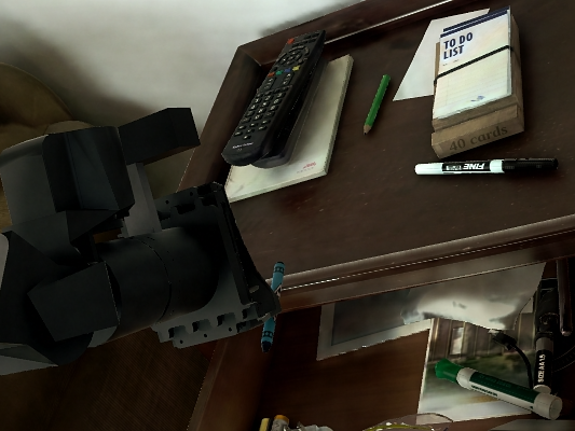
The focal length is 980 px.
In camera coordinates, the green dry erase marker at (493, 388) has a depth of 78.5 centimetres.
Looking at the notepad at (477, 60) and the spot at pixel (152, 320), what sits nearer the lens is the spot at pixel (152, 320).
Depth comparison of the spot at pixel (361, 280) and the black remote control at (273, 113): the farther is the black remote control at (273, 113).
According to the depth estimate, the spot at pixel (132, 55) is 129.4 centimetres from the camera.
